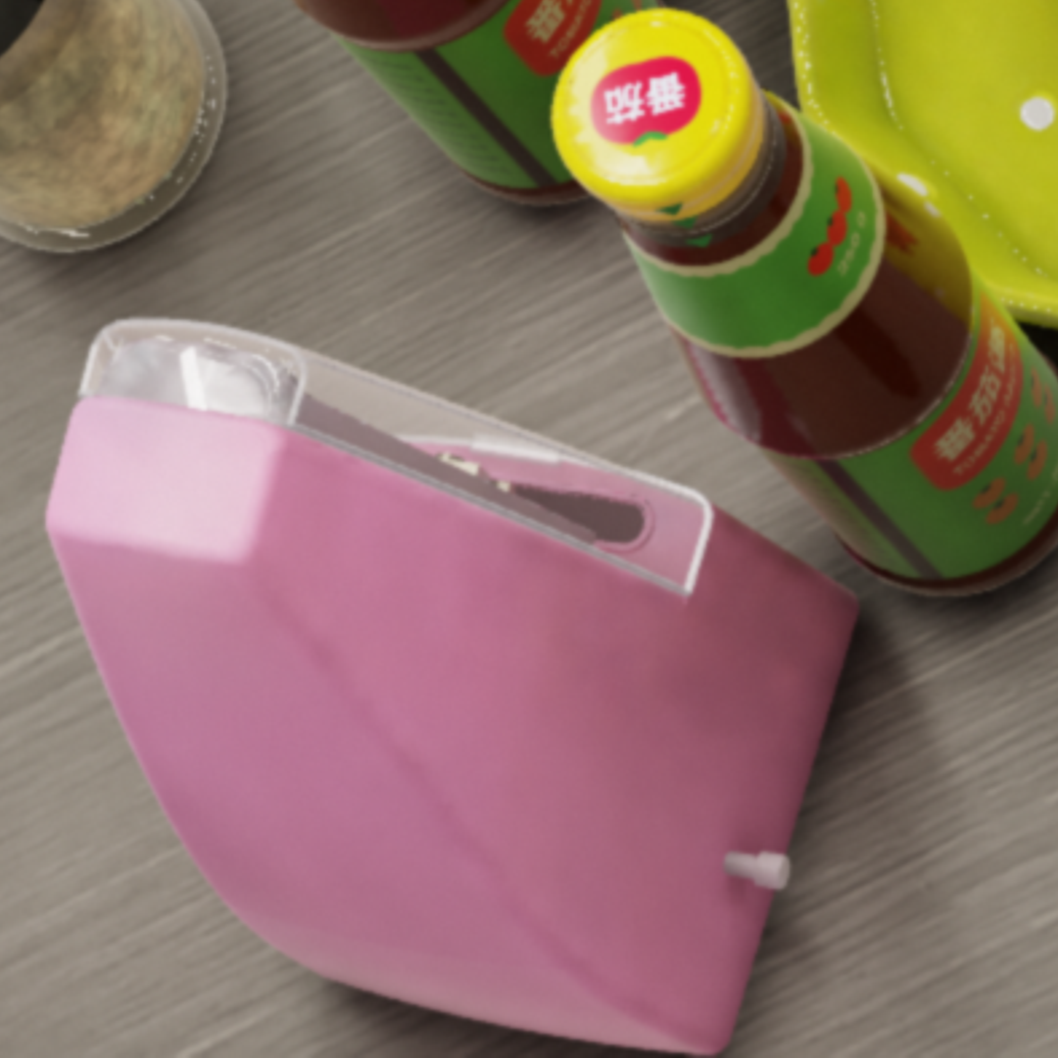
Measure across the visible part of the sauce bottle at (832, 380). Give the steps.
True span: about 4.9 cm
Opposite edges: (754, 446), (971, 264)
Apparent span = sqrt((971 - 754)^2 + (446 - 264)^2) = 283 px
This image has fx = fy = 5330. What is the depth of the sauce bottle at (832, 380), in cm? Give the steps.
Depth = focal length * true span / apparent span = 5330 * 4.9 / 283 = 92.3 cm
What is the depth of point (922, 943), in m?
0.98
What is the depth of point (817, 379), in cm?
89.6
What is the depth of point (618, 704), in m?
0.93
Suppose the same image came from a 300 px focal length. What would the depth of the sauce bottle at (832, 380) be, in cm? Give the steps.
Depth = focal length * true span / apparent span = 300 * 4.9 / 283 = 5.2 cm
